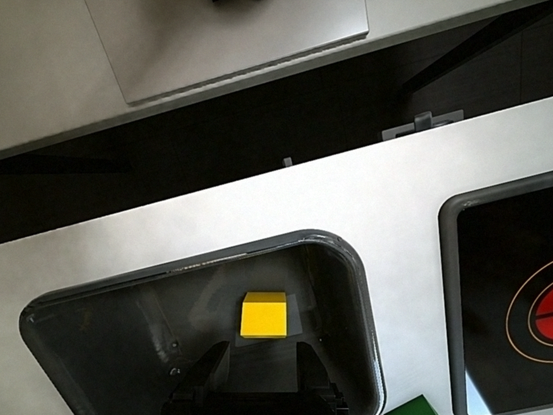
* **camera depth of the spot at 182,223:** 112 mm.
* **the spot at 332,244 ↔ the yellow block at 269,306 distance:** 97 mm.
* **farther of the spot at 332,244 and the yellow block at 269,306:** The yellow block at 269,306.
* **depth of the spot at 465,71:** 579 mm.
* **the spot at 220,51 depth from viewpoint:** 192 mm.
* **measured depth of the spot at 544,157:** 102 mm.
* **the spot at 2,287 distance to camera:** 123 mm.
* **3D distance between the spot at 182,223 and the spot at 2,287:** 134 mm.
